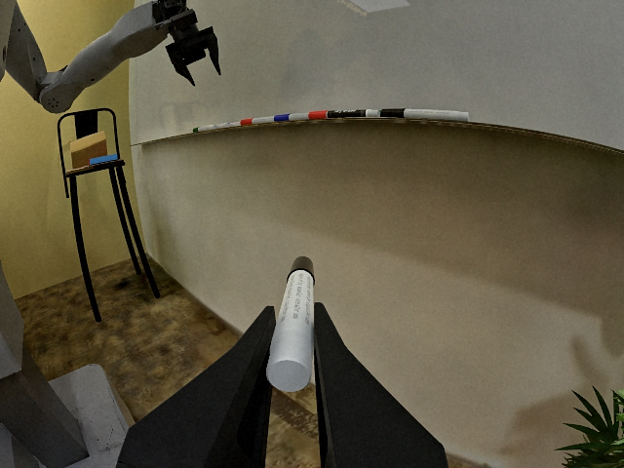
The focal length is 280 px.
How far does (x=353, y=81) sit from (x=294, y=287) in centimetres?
46.8

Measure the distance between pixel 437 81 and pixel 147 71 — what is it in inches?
57.35

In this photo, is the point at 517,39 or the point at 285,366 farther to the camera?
the point at 517,39

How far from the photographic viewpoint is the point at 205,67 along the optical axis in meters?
0.777

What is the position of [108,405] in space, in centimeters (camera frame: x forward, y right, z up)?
(46.8, -49.7, -41.8)

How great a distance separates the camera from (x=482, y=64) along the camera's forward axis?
31.9 cm

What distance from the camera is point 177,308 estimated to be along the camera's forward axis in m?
1.277

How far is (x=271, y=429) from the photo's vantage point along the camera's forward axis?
0.694m

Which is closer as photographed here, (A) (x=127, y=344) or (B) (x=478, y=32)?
(B) (x=478, y=32)

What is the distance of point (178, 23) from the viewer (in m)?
0.358

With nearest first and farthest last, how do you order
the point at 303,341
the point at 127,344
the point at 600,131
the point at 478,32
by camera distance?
the point at 303,341, the point at 600,131, the point at 478,32, the point at 127,344

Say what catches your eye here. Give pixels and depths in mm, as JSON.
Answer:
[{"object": "furniture", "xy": [90, 119], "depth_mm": 1149}, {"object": "marker", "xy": [292, 321], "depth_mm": 101}]

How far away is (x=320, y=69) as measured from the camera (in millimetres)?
512

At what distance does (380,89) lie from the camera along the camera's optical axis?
17.53 inches

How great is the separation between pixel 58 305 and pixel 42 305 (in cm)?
15.6

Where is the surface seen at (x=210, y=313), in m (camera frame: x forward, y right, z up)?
(1.257, -0.491, -0.383)

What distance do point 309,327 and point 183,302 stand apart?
1433 millimetres

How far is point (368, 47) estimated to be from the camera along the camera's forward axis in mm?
431
